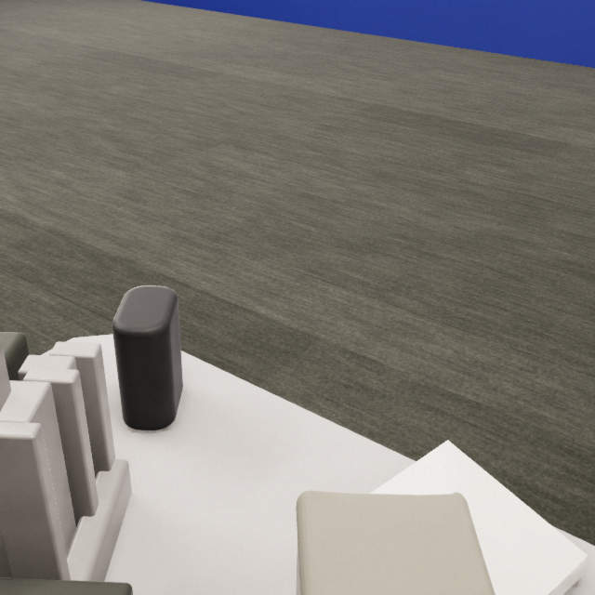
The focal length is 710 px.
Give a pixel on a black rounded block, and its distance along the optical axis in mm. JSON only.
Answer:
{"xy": [152, 334], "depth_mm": 537}

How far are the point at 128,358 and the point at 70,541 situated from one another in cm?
14.8

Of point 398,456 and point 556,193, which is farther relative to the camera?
point 556,193

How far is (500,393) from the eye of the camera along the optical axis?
1.521 m

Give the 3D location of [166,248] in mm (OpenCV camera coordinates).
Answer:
(-385, -144, 2081)

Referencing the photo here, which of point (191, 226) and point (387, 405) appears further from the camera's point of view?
point (191, 226)

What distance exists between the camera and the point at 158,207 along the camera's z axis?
234.6 cm

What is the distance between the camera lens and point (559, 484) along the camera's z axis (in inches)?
50.71

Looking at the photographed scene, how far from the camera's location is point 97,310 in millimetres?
1764

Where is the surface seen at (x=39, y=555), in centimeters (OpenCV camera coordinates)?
(-14.3, 14.3, 39.1)

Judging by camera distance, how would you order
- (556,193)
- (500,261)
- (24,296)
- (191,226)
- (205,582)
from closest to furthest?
(205,582) < (24,296) < (500,261) < (191,226) < (556,193)

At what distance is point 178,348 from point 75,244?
1601 mm

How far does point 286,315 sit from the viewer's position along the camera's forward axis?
5.818 ft

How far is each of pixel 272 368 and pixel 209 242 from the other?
2.221 ft

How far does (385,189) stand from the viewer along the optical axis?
2.562m

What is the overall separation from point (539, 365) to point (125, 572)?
133.2cm

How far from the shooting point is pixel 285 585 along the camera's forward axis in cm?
46.0

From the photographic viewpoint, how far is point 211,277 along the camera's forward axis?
1.935 metres
